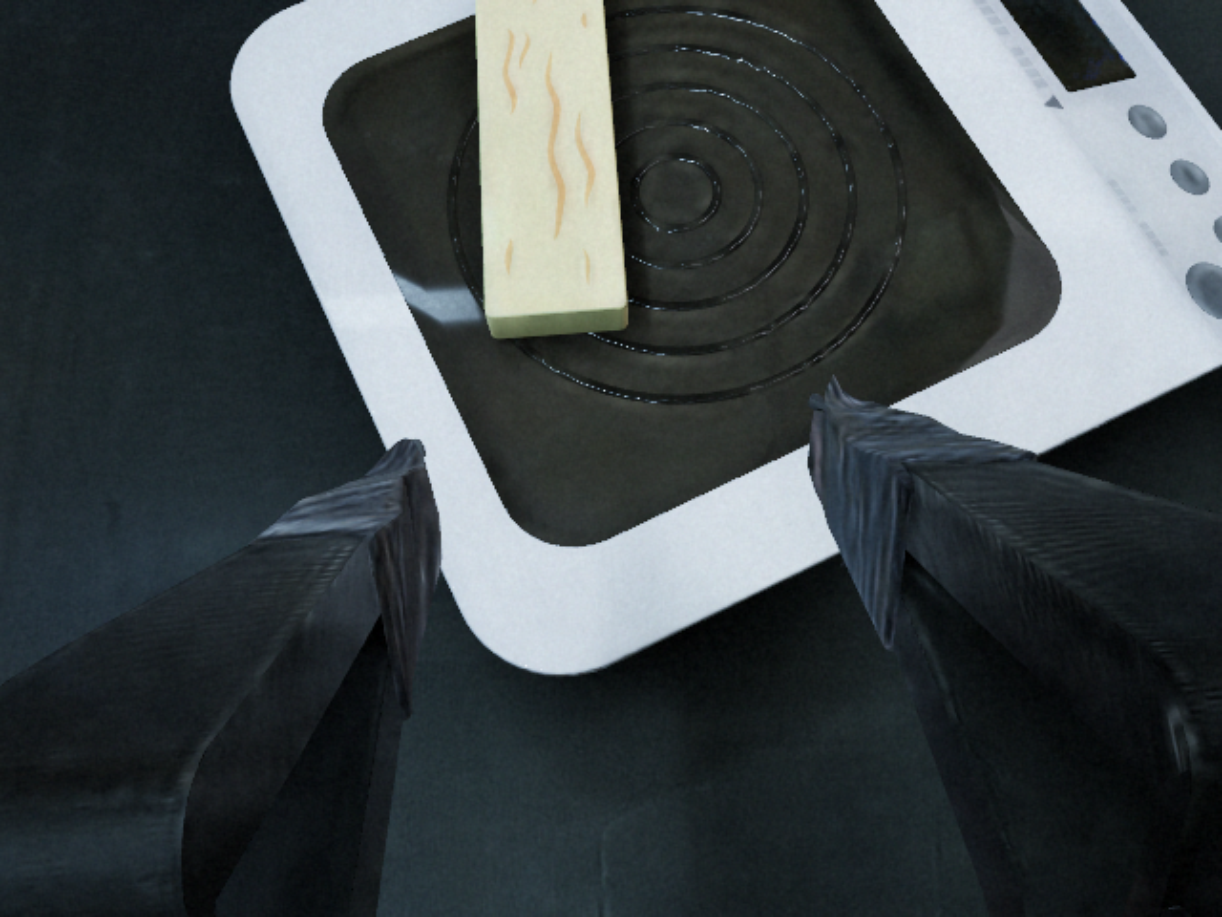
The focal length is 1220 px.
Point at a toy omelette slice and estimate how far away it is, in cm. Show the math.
Position in the image: (564, 260)
Edge pixels: (481, 170), (616, 161)
Size in pixels = √((616 − 481)² + (170 − 161)²) = 135 px
Actual size ≈ 2.5 cm
Distance from the camera = focal length × actual size ÷ size in pixels = 1220 × 2.5 ÷ 135 = 22.6 cm
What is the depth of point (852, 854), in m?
0.23
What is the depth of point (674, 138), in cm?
24.0
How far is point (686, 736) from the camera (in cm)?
23.4
